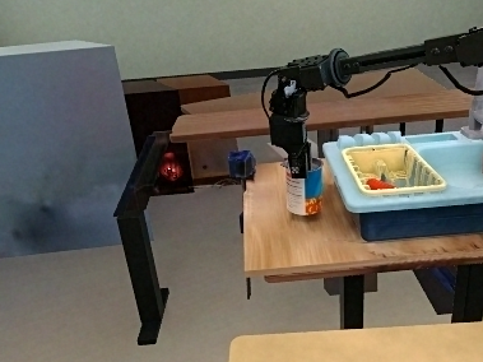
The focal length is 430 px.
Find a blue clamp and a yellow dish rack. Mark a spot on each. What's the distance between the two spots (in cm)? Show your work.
Blue clamp: at (241, 170), depth ≈ 84.8 cm
Yellow dish rack: at (357, 157), depth ≈ 79.2 cm
Gap in the image plane ≈ 21.7 cm
Depth gap = 84.8 - 79.2 = 5.6 cm
Distance = √(gap in the image plane² + depth gap²) = √(21.7² + 5.6²) = 22.4 cm
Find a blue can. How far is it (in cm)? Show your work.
Position in the image: (310, 193)
Edges: (286, 191), (322, 191)
Span in the image = 322 - 286 = 36 px
Real span ≈ 5.9 cm
Depth = focal length · real span / span in the image = 430 · 5.9 / 36 = 70.5 cm
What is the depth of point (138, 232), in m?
1.371
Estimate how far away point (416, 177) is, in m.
0.746
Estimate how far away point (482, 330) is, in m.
0.539
